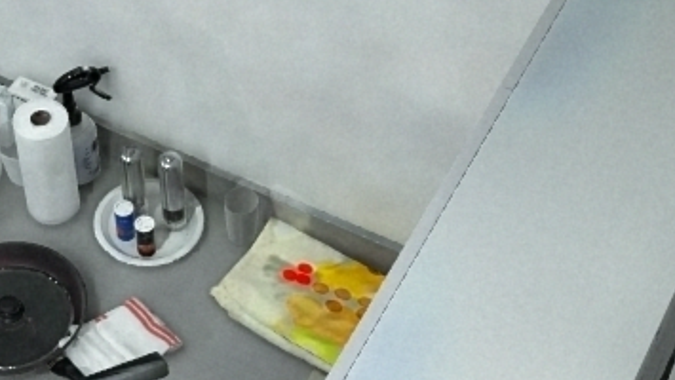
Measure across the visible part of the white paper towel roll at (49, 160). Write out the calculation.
True span ≈ 11.0 cm
Endpoints: (19, 165), (73, 157)
Span in pixels = √((73 − 19)² + (165 − 157)²) = 55 px
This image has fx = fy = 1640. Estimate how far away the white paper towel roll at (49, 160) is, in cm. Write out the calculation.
Distance = focal length × true span / span in pixels = 1640 × 11.0 / 55 = 328.0 cm
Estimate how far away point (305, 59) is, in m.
3.017
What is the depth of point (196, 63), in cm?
318.4
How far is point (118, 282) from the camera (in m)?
3.355
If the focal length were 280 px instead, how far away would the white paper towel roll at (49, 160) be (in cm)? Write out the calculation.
Distance = focal length × true span / span in pixels = 280 × 11.0 / 55 = 56.0 cm
